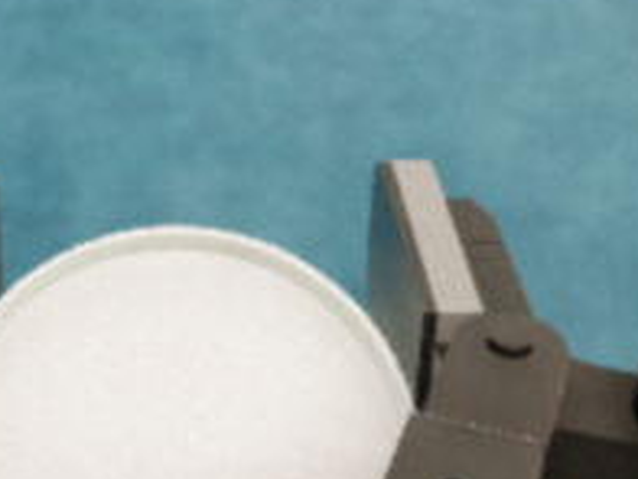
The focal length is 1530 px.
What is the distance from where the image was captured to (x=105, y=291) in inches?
7.04

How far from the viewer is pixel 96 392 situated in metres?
0.174

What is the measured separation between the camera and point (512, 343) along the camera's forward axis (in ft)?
0.529

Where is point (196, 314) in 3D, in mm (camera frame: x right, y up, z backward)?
(-14, -9, -179)

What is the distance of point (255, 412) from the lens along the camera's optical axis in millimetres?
175

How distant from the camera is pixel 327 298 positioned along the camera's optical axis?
178 mm

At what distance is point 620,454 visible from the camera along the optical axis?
0.525ft

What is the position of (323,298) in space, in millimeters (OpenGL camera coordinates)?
(0, -7, -179)

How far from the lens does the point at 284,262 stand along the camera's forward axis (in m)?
0.177

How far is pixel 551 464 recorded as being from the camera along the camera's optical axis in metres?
0.163

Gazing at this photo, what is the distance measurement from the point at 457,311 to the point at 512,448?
1.21 inches

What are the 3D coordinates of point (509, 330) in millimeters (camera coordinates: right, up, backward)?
(20, -9, -163)

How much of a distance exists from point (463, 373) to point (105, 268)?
0.151 ft

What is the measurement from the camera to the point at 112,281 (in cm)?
17.9
